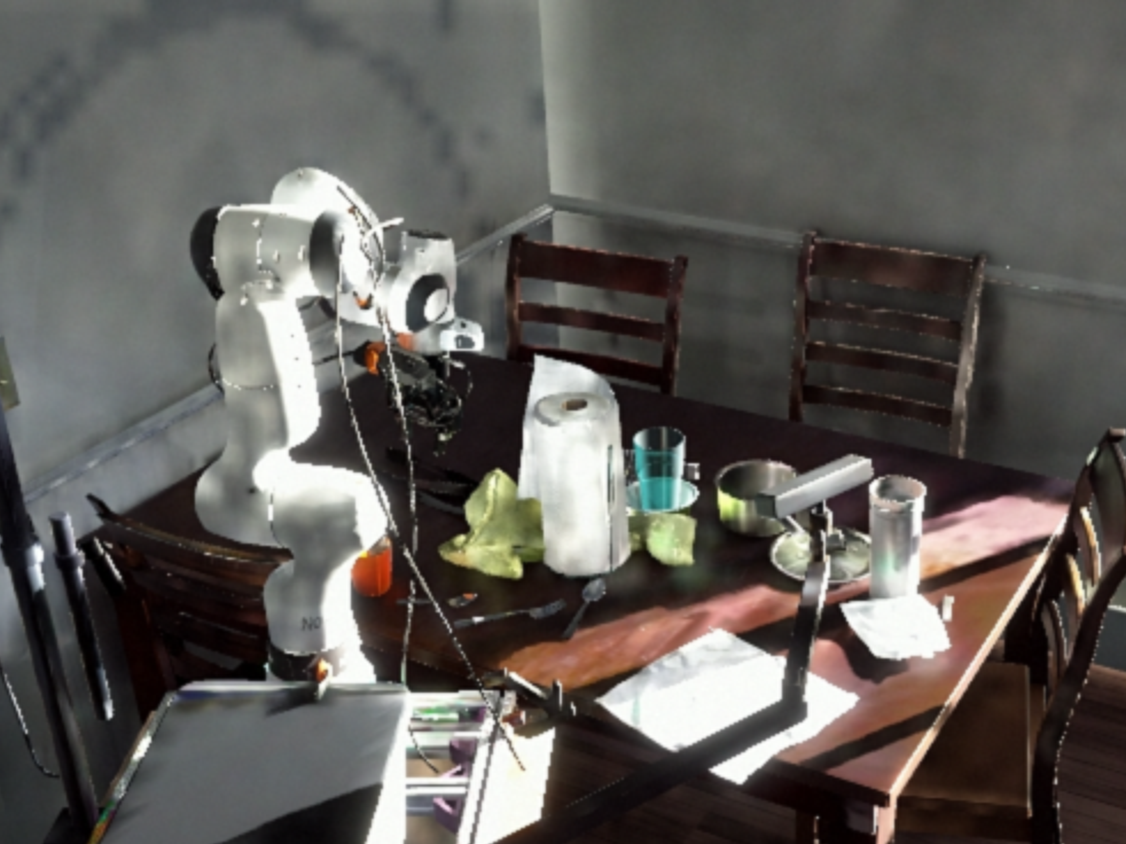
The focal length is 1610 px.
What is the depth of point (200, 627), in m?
2.637
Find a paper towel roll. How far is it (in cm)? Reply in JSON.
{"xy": [556, 446], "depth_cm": 255.7}
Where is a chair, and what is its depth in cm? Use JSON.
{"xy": [177, 622], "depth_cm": 265.0}
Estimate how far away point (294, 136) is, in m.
3.080
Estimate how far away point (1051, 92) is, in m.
3.231
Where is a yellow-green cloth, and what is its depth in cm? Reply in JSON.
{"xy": [487, 540], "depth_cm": 266.5}
